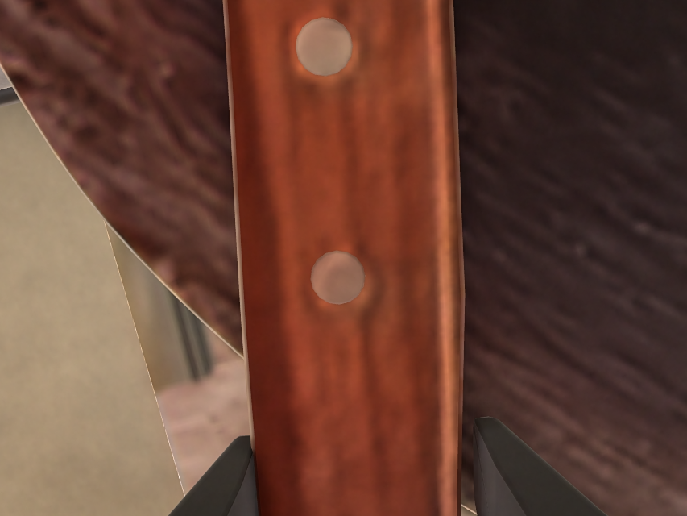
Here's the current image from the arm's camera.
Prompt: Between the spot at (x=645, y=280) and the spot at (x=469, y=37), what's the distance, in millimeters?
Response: 46 mm.

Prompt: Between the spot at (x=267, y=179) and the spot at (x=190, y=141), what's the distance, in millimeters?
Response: 30 mm.

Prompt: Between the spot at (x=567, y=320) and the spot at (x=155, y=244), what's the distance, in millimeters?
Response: 64 mm.

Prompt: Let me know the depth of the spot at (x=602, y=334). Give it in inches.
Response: 5.1 in.

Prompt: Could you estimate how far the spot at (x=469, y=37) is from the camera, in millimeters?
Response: 123 mm.

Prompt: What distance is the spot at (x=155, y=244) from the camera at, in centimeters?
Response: 12.5 cm.

